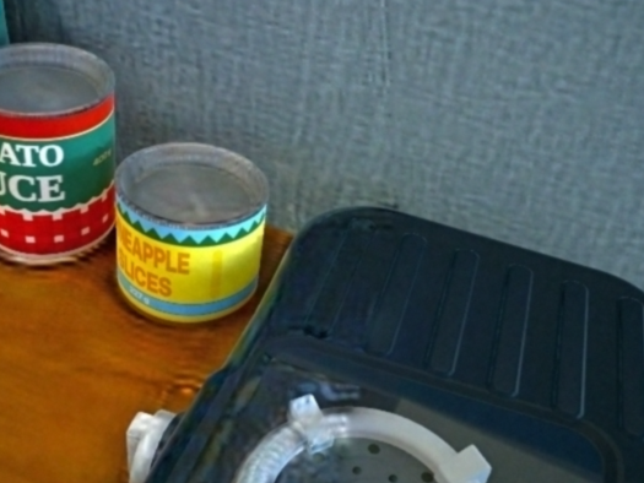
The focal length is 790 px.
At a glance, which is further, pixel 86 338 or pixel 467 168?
pixel 467 168

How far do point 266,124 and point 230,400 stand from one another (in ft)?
0.528

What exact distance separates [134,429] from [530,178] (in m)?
0.200

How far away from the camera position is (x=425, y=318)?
0.317 meters

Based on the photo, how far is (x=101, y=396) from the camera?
0.315 metres

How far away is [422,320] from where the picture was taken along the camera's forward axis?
1.034 ft

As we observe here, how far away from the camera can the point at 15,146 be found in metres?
0.332

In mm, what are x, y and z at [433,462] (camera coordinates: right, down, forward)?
(36, 72, 258)

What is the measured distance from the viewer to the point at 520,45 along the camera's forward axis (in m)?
0.321

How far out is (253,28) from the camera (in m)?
0.359

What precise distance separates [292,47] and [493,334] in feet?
0.508

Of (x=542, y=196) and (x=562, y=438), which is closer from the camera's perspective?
(x=562, y=438)

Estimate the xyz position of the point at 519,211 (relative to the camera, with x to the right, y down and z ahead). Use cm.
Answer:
(9.0, -1.4, 36.3)

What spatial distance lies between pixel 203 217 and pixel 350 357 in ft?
0.300

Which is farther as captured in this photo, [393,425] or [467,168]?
[467,168]

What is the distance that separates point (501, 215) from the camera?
36.8 cm

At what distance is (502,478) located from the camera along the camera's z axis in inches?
10.43

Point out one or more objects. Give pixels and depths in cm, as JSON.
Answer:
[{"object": "stove knob", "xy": [150, 435], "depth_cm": 26.8}]
